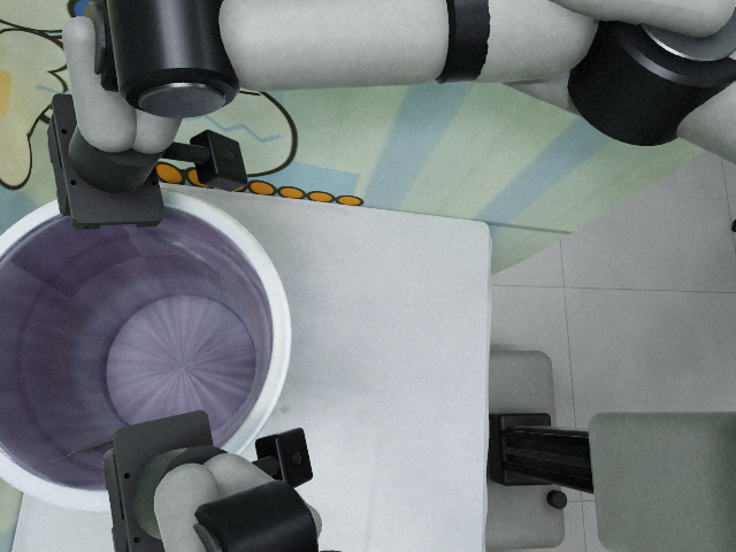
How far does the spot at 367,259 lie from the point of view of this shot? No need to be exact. About 87 centimeters from the camera.
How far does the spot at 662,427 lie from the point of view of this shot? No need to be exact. About 60 centimeters from the camera.
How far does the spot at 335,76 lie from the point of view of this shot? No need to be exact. About 32 centimeters from the camera.
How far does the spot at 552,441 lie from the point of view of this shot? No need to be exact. About 107 centimeters from the camera.
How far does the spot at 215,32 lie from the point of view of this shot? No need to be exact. About 30 centimeters from the camera.
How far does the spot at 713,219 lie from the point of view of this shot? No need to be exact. About 186 centimeters from the camera.
